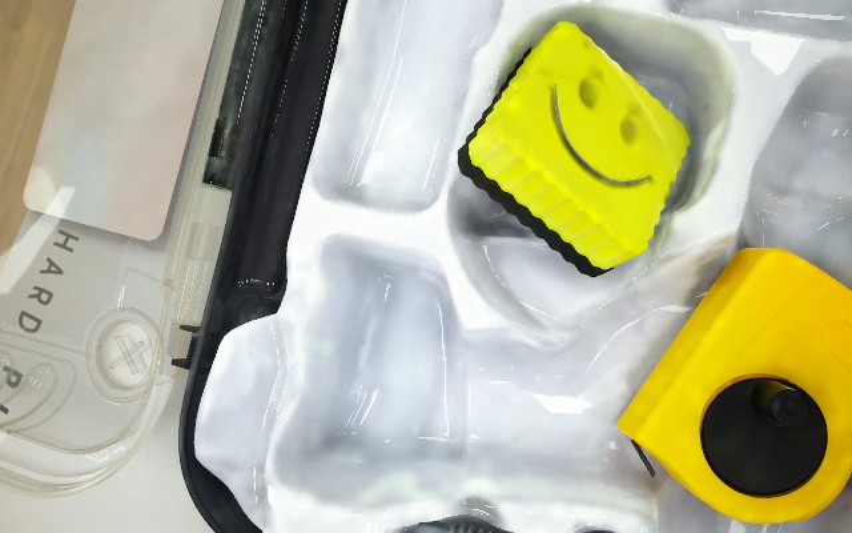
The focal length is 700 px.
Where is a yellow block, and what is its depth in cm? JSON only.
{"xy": [578, 168], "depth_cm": 17.3}
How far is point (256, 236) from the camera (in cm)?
22.0
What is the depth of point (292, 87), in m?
0.222
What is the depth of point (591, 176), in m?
0.175
